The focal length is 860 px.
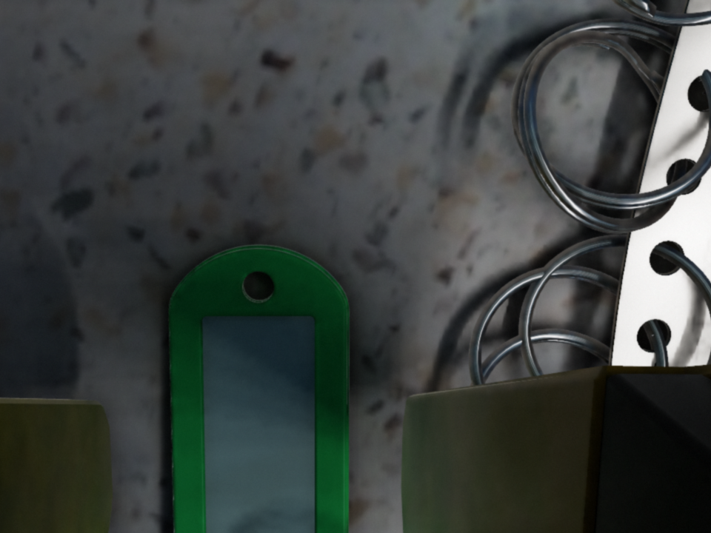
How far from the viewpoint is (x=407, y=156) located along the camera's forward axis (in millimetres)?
103

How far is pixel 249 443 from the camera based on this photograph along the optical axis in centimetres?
10.5

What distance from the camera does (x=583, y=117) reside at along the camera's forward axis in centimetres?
10.3

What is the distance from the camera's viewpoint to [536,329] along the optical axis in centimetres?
10.8

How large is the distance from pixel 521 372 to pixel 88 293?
5.5 centimetres

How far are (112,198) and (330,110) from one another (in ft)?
0.092

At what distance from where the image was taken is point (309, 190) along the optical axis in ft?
0.339

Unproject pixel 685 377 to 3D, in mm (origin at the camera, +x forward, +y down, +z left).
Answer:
(33, 4, -12)

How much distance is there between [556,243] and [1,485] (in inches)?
2.73

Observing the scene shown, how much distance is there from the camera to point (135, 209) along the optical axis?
103 mm

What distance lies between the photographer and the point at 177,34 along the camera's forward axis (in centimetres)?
9.9

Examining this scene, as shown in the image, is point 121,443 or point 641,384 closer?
point 641,384

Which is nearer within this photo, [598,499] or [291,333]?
[598,499]

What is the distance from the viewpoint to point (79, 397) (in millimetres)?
107

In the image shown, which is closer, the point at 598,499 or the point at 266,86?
the point at 598,499

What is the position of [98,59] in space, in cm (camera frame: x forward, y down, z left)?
(9.9, -2.4, 3.0)

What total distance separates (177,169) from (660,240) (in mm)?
57
